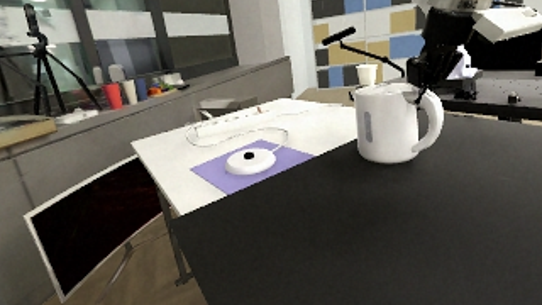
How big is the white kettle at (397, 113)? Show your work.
True span ~ 16.9 cm
Edge pixels: (394, 83), (404, 160)
Span in the image = sqrt((404 - 394)**2 + (160 - 83)**2) = 78 px
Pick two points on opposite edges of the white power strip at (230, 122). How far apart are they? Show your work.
True span ~ 32.0 cm
Edge pixels: (196, 131), (275, 111)
Span in the image = sqrt((275 - 196)**2 + (131 - 111)**2) = 81 px
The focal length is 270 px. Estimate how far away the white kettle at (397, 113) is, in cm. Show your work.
Depth = focal length * true span / span in the image = 270 * 16.9 / 78 = 58.5 cm
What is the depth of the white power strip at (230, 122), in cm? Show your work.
Depth = focal length * true span / span in the image = 270 * 32.0 / 81 = 106.7 cm
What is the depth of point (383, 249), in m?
0.37
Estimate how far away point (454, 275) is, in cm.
31.6
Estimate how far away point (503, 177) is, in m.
0.49
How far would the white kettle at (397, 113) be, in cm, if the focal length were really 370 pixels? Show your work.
Depth = focal length * true span / span in the image = 370 * 16.9 / 78 = 80.2 cm
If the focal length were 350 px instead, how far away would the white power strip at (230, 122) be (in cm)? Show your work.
Depth = focal length * true span / span in the image = 350 * 32.0 / 81 = 138.3 cm
